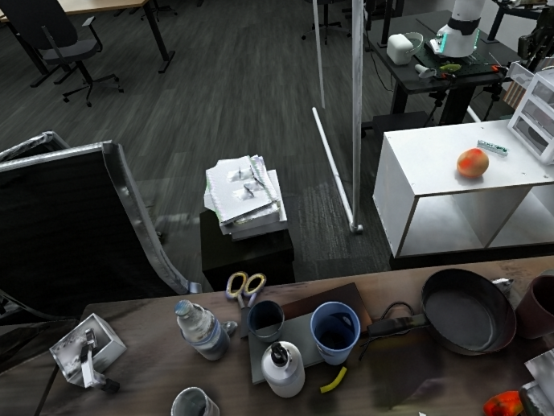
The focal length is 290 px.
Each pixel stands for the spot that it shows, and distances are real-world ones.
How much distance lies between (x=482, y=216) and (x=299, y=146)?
61.58 inches

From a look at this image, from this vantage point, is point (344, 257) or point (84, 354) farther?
point (344, 257)

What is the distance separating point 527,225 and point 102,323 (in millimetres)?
1325

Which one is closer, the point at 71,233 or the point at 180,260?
the point at 71,233

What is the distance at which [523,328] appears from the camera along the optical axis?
55.1 centimetres

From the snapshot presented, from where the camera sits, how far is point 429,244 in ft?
3.25

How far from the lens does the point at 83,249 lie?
0.74m

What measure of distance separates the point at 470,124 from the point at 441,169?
10.53 inches

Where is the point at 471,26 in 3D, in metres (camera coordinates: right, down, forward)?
(0.820, -0.761, 1.179)

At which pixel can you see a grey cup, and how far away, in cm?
(194,411), 54.5 cm

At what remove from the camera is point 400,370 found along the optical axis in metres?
0.56

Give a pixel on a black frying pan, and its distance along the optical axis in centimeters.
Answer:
(451, 316), 61.2 centimeters

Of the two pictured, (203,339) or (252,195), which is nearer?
(203,339)

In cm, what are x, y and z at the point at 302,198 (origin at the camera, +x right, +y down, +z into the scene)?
(18.1, -6.3, 195.8)

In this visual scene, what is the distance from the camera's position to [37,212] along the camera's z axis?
671 millimetres

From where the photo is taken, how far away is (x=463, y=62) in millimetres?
1310

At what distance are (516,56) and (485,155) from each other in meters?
1.01

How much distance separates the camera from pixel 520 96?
198.6 centimetres

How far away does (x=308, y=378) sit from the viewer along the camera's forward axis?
578mm
